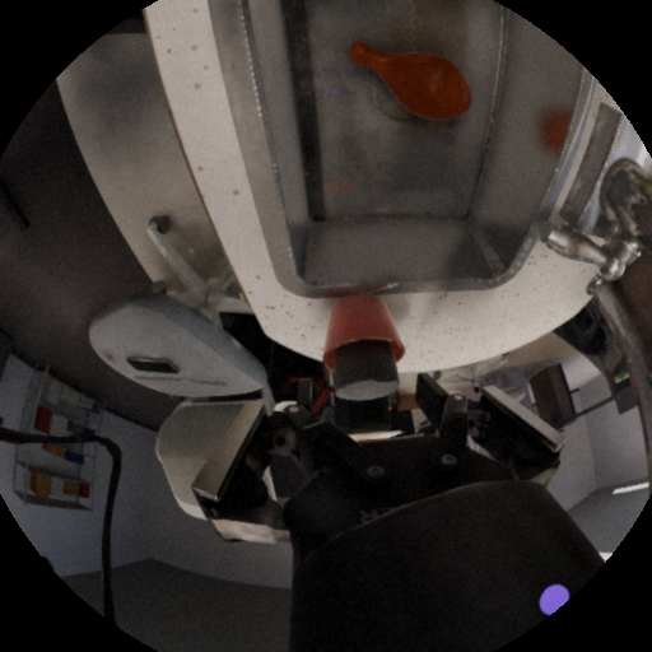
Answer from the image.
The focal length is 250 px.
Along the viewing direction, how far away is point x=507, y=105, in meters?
0.091 meters.

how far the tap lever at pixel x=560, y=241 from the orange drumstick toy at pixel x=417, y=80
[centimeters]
12.1 centimeters.

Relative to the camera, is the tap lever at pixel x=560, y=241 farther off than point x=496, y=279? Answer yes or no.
No.

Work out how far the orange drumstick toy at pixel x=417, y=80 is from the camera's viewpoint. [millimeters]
86 millimeters.

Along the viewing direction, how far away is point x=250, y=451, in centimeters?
9.1 centimeters.

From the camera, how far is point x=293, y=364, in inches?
33.8 inches.

